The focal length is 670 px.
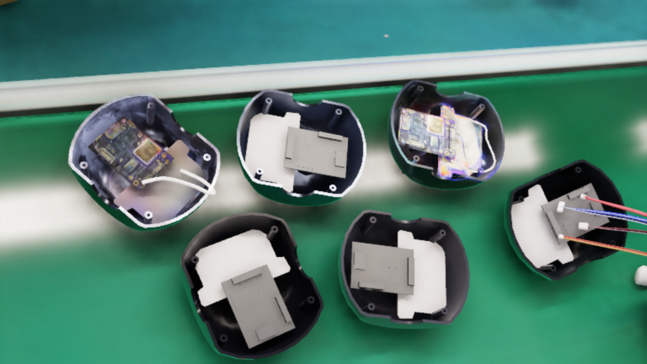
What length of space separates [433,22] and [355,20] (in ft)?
0.284

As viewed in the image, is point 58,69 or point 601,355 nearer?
point 58,69

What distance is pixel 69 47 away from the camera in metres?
0.579

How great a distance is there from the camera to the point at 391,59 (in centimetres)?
66.1

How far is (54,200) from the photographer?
533 mm

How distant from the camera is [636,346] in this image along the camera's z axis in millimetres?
621

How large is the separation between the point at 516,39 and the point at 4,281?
55.0cm

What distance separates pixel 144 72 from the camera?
0.589 metres

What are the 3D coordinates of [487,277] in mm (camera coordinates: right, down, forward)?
(150, 87, 608)

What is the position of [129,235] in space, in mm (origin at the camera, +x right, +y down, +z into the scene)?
(-157, 43, 537)

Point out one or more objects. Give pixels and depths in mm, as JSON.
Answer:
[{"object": "black rounded housing", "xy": [245, 267], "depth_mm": 527}]

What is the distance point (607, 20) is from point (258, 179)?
477 mm

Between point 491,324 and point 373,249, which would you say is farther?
point 491,324

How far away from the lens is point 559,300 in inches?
24.36

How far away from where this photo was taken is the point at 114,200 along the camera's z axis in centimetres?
52.0

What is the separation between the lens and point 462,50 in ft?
2.275

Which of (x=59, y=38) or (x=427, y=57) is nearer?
(x=59, y=38)

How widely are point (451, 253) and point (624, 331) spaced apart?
196mm
